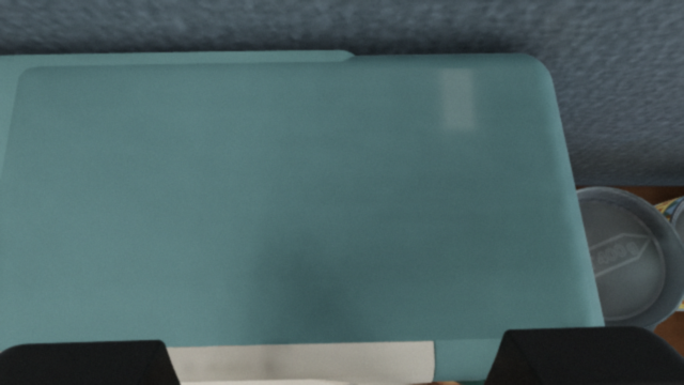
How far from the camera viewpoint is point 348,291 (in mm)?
119

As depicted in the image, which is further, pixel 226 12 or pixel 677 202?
pixel 677 202

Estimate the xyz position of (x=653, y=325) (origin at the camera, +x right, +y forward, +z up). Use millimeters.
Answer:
(133, 179, -57)

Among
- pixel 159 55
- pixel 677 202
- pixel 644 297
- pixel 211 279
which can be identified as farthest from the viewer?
pixel 677 202

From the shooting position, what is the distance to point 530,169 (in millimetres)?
129

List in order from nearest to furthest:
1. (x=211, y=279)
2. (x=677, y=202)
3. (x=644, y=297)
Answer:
(x=211, y=279) → (x=644, y=297) → (x=677, y=202)

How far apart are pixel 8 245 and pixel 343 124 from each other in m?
0.105

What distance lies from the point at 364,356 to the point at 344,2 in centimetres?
10.3

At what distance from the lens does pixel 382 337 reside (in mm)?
116

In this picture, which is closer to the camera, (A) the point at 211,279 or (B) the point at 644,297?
(A) the point at 211,279

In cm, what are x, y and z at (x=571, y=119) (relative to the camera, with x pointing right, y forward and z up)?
(11.5, 21.0, 3.7)

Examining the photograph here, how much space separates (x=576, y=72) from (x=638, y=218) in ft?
0.277

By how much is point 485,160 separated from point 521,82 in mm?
31

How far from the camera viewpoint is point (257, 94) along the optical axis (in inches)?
5.33

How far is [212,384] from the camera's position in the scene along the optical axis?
115 millimetres

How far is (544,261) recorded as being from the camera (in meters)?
0.121

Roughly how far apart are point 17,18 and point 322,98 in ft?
0.318

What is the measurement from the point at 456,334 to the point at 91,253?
0.351ft

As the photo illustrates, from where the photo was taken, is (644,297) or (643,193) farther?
(643,193)

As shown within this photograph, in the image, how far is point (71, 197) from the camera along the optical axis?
0.126m

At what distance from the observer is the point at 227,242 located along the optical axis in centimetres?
12.2

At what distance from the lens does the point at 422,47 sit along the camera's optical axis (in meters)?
0.149

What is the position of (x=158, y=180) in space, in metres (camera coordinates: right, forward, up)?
(-0.056, 0.127, 0.004)
